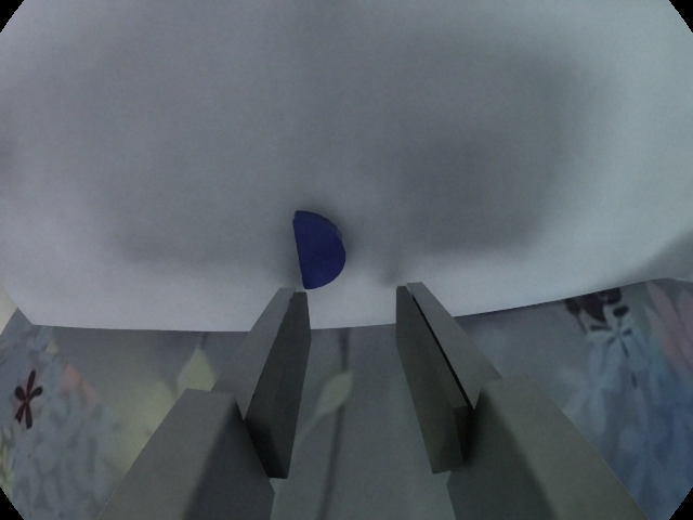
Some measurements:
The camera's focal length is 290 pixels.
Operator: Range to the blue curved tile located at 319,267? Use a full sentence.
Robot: The z-distance from the camera to the blue curved tile located at 319,267 is 8.1 cm.
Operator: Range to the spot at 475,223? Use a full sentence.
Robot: The z-distance from the camera to the spot at 475,223 is 7.8 cm.
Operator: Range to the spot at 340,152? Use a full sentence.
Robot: The z-distance from the camera to the spot at 340,152 is 6.4 cm.
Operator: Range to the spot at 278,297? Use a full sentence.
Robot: The z-distance from the camera to the spot at 278,297 is 6.5 cm.
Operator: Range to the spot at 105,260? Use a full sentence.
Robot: The z-distance from the camera to the spot at 105,260 is 8.2 cm.
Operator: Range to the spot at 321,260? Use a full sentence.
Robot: The z-distance from the camera to the spot at 321,260 is 7.9 cm.
